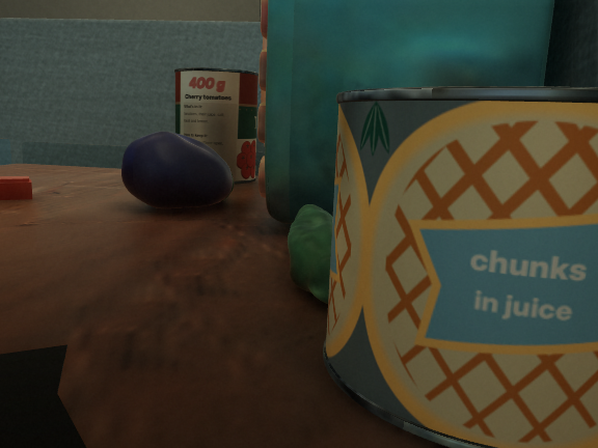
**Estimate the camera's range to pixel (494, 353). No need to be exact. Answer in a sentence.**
Pixel (494, 353) sits about 8 cm away.

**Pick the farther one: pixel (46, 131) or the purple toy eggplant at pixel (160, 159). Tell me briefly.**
Probably pixel (46, 131).

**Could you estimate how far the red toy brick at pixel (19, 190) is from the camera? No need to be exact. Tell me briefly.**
29 cm, roughly.

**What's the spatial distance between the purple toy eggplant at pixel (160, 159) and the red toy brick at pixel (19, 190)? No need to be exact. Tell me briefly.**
Just about 9 cm.

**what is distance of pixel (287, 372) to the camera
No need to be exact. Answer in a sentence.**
Pixel (287, 372) sits about 10 cm away.

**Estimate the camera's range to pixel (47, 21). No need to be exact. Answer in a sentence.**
The camera is 53 cm from pixel (47, 21).

